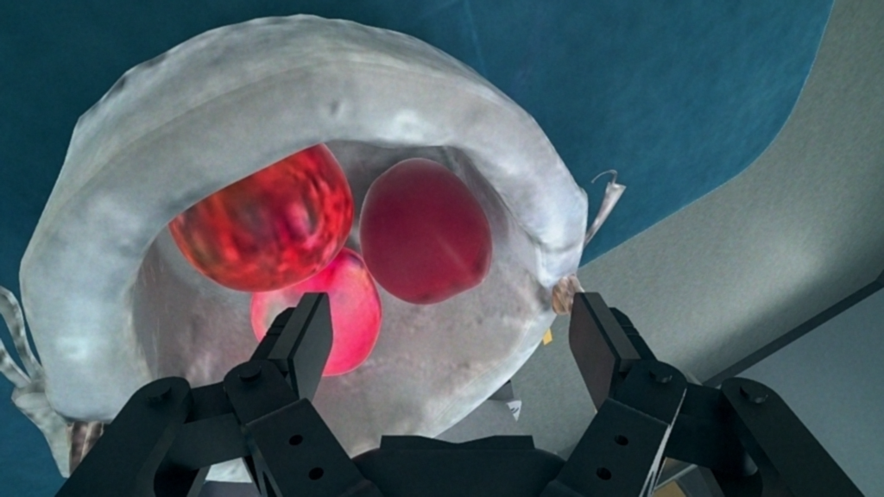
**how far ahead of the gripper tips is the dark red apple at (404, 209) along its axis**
6.4 cm

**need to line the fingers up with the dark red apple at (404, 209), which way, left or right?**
left

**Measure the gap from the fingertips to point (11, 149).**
20.0 cm

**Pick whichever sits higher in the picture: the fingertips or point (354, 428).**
the fingertips

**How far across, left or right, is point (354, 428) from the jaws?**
5.5 cm left

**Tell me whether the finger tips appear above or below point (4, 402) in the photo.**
above

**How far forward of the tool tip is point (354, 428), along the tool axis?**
6.6 cm

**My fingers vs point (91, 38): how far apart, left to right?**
14.2 cm left

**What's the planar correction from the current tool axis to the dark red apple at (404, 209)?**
2.1 cm left / 1.4 cm up

